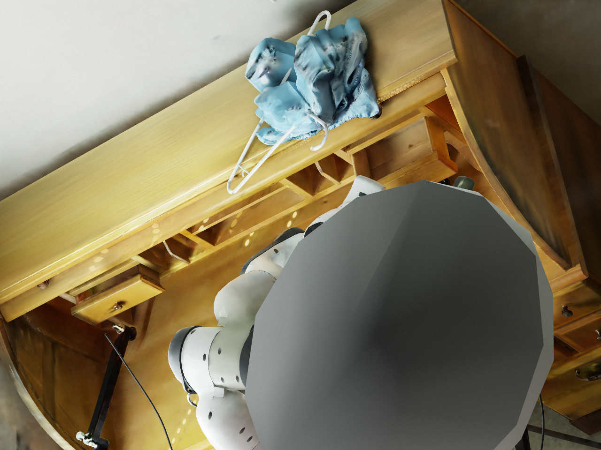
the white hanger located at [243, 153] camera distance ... 3.86 m.
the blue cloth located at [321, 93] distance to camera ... 3.70 m.
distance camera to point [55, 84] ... 3.99 m.
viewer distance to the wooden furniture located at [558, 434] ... 4.43 m.
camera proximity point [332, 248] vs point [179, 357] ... Point [332, 248].
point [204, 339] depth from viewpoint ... 3.36 m.
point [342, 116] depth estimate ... 3.75 m.
